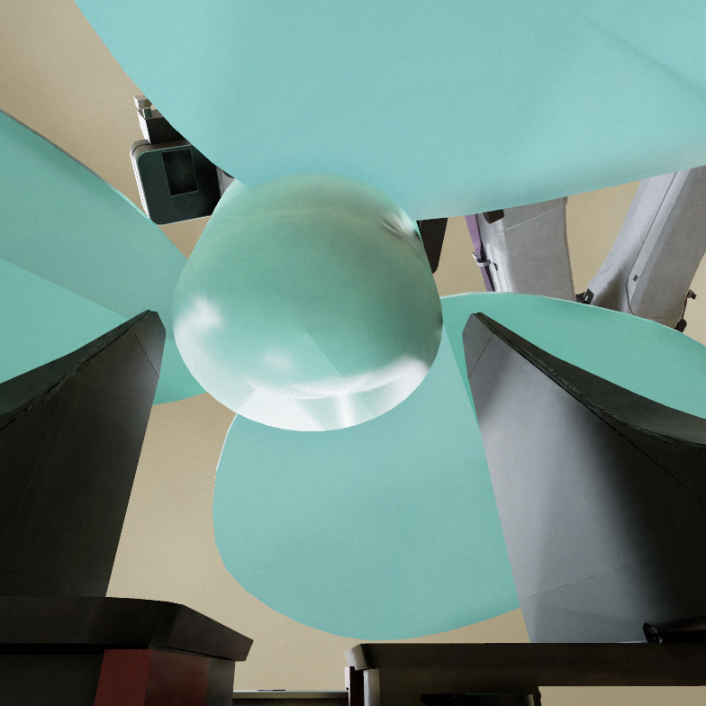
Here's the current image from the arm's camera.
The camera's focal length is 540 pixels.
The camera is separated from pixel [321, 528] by 216 mm.
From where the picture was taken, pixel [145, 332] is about 136 mm away.
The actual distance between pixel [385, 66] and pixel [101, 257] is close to 103 mm.
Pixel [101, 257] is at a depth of 166 mm.
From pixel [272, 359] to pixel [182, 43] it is 82 mm.
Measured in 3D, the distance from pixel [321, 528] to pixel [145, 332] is 116 mm.
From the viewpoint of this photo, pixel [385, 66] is 132 mm away.
